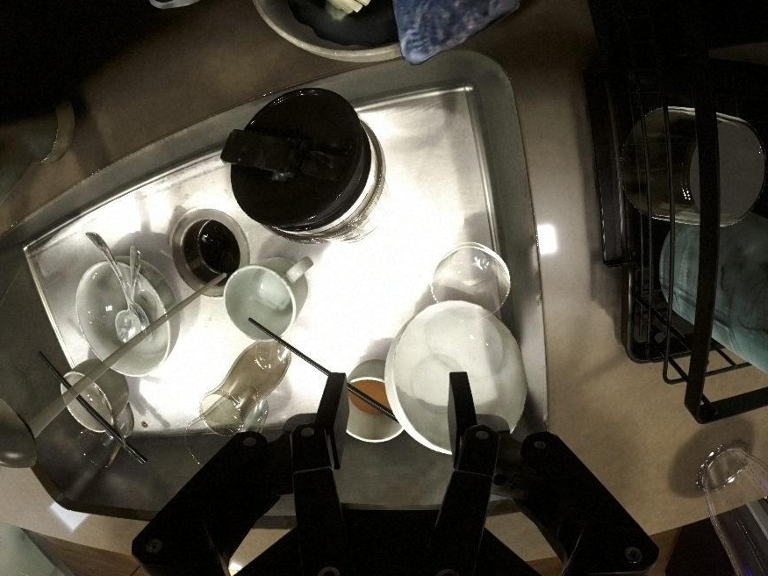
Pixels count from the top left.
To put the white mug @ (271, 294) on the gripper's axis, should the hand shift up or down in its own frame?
In the gripper's own frame, the vertical direction toward the white mug @ (271, 294) is down.
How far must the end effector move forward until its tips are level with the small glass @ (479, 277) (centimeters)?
The forward distance from the fingertips along the gripper's pointing direction to the small glass @ (479, 277) is 28.8cm.
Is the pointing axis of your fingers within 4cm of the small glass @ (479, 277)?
nope
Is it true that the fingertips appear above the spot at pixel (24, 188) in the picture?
Nope.
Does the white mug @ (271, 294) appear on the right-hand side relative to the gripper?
nope
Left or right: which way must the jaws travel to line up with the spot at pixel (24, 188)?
To grasp the spot at pixel (24, 188), the jaws have to slide left.
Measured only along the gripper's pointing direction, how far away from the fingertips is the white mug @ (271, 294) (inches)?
The remaining forward travel before the fingers are even with the white mug @ (271, 294) is 10.0in.
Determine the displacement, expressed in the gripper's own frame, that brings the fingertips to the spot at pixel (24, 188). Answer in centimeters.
The hand-frame displacement from the fingertips to the spot at pixel (24, 188) is 35.7cm left, 10.9cm up and 14.4cm forward.
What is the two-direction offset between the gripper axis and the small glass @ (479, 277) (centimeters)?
To center the small glass @ (479, 277) on the tool axis, the gripper moves 8.2cm right and 4.6cm down.
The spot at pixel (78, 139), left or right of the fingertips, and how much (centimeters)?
To be in line with the spot at pixel (78, 139), the fingertips should slide 26.7cm left.
